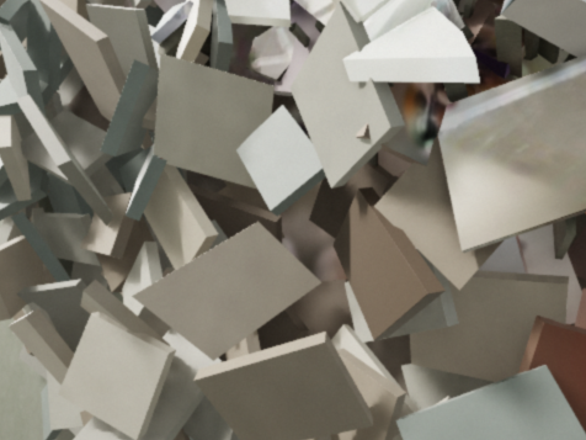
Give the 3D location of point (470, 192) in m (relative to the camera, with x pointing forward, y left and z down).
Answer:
(0.347, -0.163, -0.025)

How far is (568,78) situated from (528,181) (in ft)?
0.307

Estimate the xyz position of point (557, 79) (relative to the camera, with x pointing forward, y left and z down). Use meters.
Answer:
(0.324, -0.228, -0.121)

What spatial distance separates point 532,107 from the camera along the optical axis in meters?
0.331

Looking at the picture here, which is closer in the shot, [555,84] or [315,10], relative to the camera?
[555,84]

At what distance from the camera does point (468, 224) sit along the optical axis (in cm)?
34.3

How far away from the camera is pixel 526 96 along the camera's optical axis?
0.335m

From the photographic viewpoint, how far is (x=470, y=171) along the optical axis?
0.350 m

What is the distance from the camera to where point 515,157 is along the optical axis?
0.332 metres

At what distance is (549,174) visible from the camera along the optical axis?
1.033ft

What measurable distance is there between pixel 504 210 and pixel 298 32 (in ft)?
1.006

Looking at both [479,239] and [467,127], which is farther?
[467,127]

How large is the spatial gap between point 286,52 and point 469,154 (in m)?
0.289

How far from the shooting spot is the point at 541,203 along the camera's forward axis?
0.315 meters

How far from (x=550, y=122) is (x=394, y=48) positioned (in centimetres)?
14.8

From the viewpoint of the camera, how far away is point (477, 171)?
0.347 meters

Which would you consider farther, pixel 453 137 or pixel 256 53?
pixel 256 53
